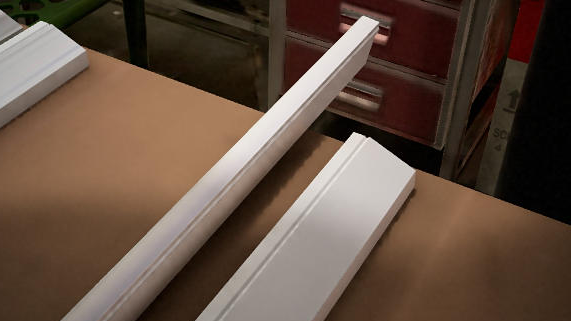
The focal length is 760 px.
[request] Can you tell me whether the spot at 314,103 or the drawer @ 401,96 is closer to the camera?
[reply] In the depth comparison of the spot at 314,103 and the drawer @ 401,96, the closer one is the spot at 314,103.
[request] Does the spot at 284,274 lie beyond 47 centimeters of the camera? Reply YES or NO.
[reply] NO
[request] What is the Euclidean distance between the spot at 284,274 and the drawer @ 401,96 in centimetres?
[reply] The straight-line distance between the spot at 284,274 and the drawer @ 401,96 is 103.6 centimeters.
[request] Can you tell how far the spot at 459,46 is from the camera in centimetres?
[reply] Along the camera's viewing axis, the spot at 459,46 is 117.6 centimeters out.
[request] Which object lies further away from the lens, the spot at 520,63 or the spot at 207,236?
[reply] Looking at the spot at 520,63 and the spot at 207,236, the one further back is the spot at 520,63.
[request] Which is nearer to us in this shot, the spot at 151,248 or the spot at 515,172?
[reply] Of the spot at 151,248 and the spot at 515,172, the one in front from the camera's view is the spot at 151,248.
[request] Between the spot at 520,63 and the spot at 515,172, what's the distance in centimetres?
[reply] From the spot at 520,63 to the spot at 515,172 it is 63.1 centimeters.
